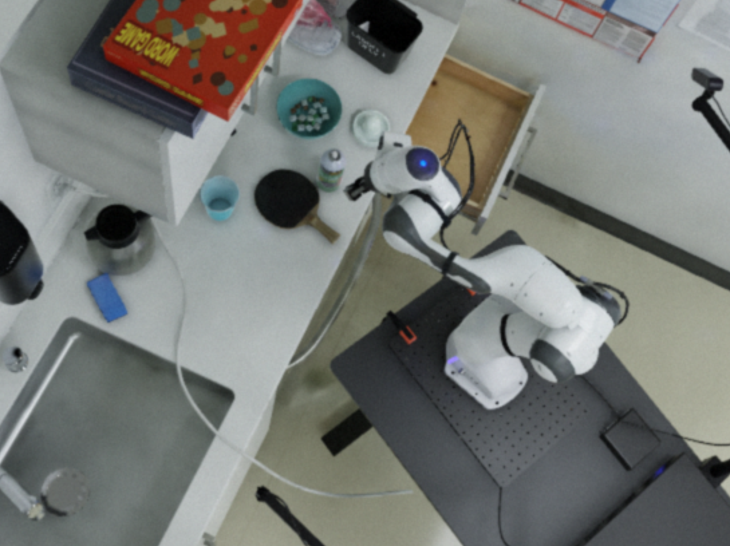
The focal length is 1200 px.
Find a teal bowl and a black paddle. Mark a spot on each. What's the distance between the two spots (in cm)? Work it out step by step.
Teal bowl: at (294, 93), depth ≈ 317.3 cm
Black paddle: at (277, 201), depth ≈ 305.8 cm
Difference in the image plane ≈ 28.3 cm
Depth difference = 317.3 − 305.8 = 11.5 cm
Distance = √(difference in the image plane² + depth difference²) = √(28.3² + 11.5²) = 30.5 cm
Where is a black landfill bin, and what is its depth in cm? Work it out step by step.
Pixel: (378, 20)
Edges: (349, 7), (410, 50)
Span in the image = √((410 − 349)² + (50 − 7)²) = 75 px
Actual span ≈ 19.8 cm
Distance from the camera = focal length × actual span / span in the image = 1200 × 19.8 / 75 = 316.8 cm
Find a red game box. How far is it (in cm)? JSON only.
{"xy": [170, 43], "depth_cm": 204.1}
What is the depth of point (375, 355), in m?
2.987
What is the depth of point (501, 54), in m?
3.444
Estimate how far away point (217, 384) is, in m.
2.898
